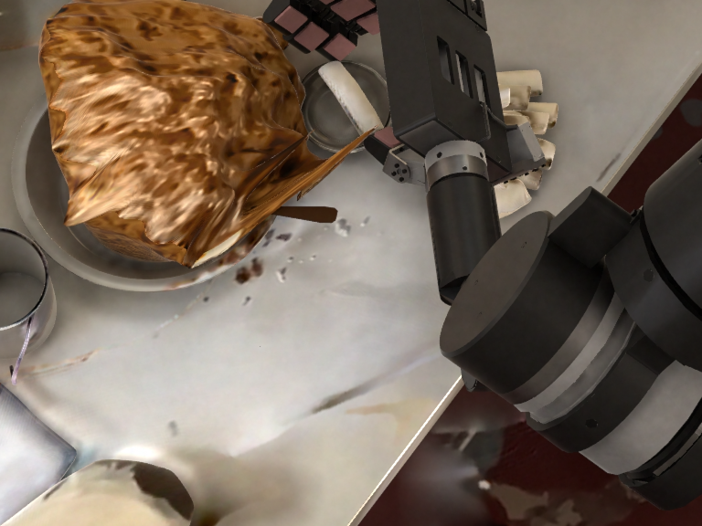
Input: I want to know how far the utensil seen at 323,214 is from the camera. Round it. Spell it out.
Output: one hundred forty-eight centimetres
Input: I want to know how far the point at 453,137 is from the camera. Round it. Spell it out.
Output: one hundred thirty-seven centimetres
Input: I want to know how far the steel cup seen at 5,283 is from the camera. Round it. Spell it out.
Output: one hundred fifty-four centimetres
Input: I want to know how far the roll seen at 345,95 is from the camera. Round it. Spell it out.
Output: one hundred fifty-six centimetres
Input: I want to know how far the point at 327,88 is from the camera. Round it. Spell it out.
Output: one hundred sixty-one centimetres
